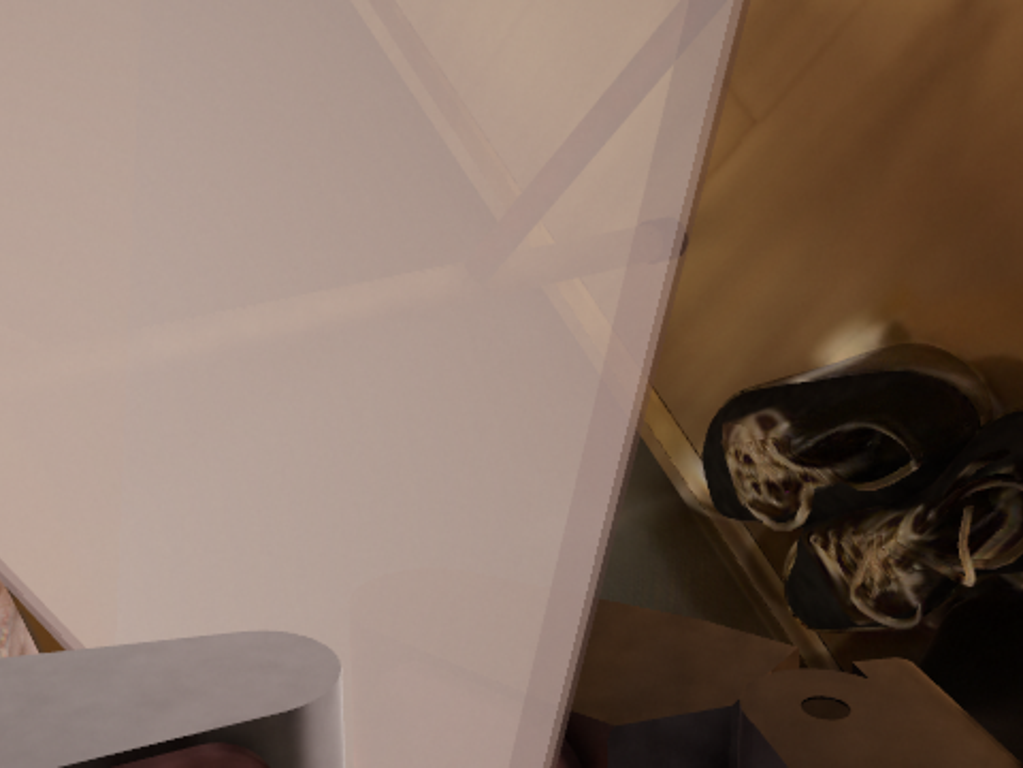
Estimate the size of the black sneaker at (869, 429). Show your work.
Actual size ≈ 18.8 cm
Edge pixels: (705, 479), (988, 394)
Size in pixels = √((988 − 705)² + (479 − 394)²) = 295 px
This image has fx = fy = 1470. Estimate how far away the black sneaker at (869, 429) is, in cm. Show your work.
Distance from the camera = focal length × actual size ÷ size in pixels = 1470 × 18.8 ÷ 295 = 93.7 cm
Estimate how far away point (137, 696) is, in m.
0.163
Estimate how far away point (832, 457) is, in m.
0.880
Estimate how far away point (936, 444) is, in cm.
82.5
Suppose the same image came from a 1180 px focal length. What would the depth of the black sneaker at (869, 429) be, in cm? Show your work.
Distance from the camera = focal length × actual size ÷ size in pixels = 1180 × 18.8 ÷ 295 = 75.2 cm
